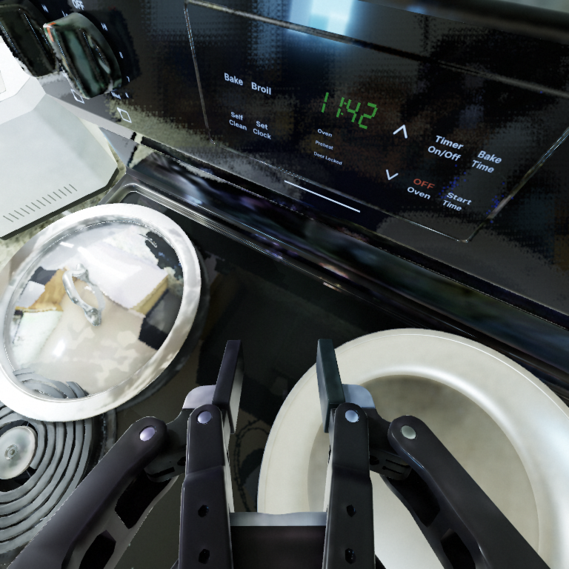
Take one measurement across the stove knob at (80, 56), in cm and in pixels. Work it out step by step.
Real span ≈ 4.5 cm
Edges: (60, 66), (108, 43)
Span in the image = √((108 - 60)² + (66 - 43)²) = 53 px
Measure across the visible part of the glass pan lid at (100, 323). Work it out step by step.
Real span ≈ 30.9 cm
Edges: (100, 205), (100, 414)
Span in the image = 414 - 205 = 209 px
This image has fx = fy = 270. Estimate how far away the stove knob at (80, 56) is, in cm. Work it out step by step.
Depth = focal length · real span / span in the image = 270 · 4.5 / 53 = 22.9 cm
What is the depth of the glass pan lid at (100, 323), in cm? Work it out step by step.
Depth = focal length · real span / span in the image = 270 · 30.9 / 209 = 39.9 cm
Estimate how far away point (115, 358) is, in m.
0.350
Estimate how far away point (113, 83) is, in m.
0.245
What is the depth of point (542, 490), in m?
0.268
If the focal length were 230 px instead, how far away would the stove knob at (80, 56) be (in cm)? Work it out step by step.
Depth = focal length · real span / span in the image = 230 · 4.5 / 53 = 19.5 cm
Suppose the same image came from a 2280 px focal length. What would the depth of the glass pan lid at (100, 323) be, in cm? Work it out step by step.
Depth = focal length · real span / span in the image = 2280 · 30.9 / 209 = 337.1 cm
